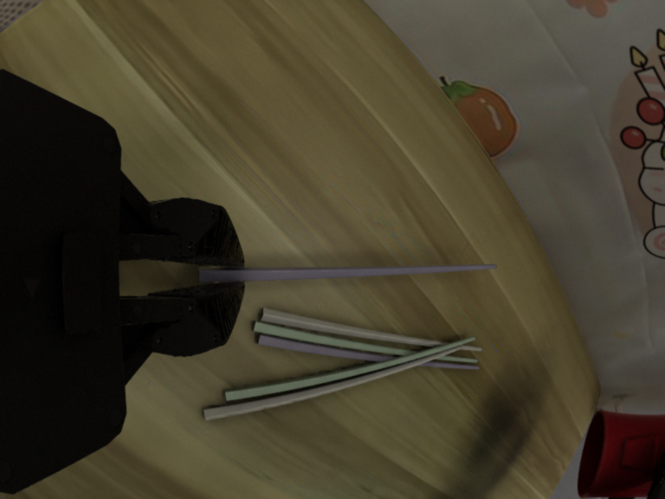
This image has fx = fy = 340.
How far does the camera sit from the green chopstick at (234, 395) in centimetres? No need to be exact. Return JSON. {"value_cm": 22}
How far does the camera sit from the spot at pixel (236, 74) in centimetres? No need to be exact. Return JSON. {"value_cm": 25}
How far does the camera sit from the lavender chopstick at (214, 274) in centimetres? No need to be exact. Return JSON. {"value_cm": 19}
